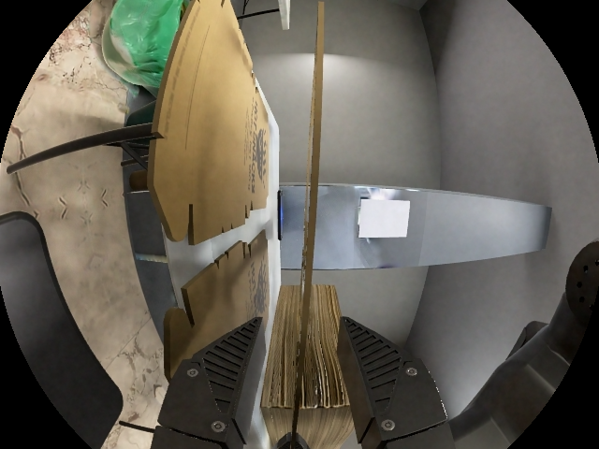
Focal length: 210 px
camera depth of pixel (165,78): 7.7 centimetres
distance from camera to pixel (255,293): 31.3 centimetres
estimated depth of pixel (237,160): 22.0 centimetres
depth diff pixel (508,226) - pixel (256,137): 46.5 centimetres
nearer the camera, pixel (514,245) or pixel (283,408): Pixel (283,408)
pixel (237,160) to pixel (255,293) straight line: 20.2 centimetres
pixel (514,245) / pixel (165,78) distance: 158.0 centimetres
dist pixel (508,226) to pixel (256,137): 135.6 centimetres
